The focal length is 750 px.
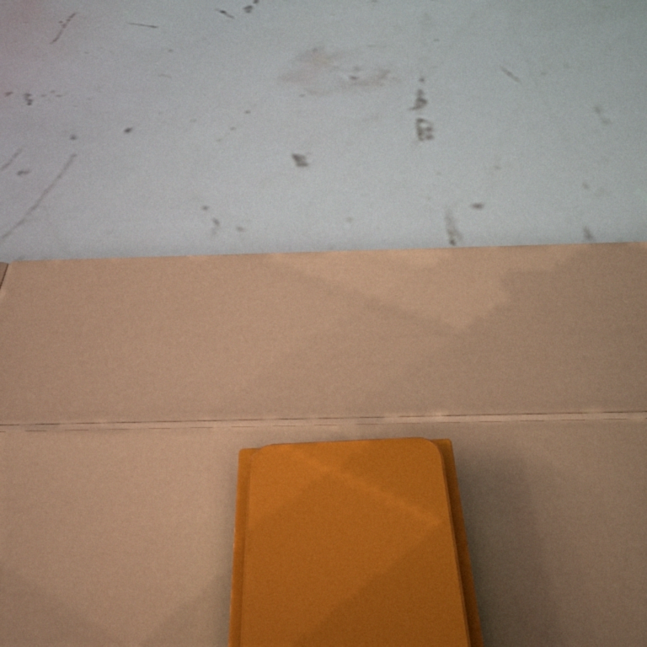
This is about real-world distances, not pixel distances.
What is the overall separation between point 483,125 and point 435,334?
7.3 centimetres

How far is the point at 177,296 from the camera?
151 millimetres

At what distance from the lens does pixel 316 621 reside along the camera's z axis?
8.6 centimetres

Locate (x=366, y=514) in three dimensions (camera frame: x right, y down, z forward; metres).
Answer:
(0.005, 0.024, 0.094)

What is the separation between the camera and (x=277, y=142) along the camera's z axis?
188 millimetres

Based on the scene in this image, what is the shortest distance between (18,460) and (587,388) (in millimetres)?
101

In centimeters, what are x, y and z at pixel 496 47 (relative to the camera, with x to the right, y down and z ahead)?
(4.9, -7.8, 21.1)

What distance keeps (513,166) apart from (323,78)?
0.060m

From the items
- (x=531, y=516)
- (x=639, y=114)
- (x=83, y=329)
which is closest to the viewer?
(x=531, y=516)

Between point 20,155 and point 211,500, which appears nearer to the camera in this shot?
point 211,500

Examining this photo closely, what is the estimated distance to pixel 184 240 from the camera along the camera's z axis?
167 millimetres

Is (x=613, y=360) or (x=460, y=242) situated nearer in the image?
(x=613, y=360)

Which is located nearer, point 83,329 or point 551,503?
point 551,503

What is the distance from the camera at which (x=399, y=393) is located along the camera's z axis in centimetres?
13.5

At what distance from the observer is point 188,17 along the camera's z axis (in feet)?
0.756

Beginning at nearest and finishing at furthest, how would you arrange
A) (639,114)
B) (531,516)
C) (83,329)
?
(531,516)
(83,329)
(639,114)

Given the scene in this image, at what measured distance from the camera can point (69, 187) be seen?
181mm

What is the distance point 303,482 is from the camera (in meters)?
0.098

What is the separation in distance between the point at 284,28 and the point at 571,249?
11.9 centimetres

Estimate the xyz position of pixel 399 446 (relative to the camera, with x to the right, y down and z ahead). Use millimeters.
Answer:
(10, 16, 100)

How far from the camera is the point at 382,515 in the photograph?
0.309ft

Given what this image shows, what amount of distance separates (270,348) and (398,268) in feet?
0.104

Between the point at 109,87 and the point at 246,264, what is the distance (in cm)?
8.6
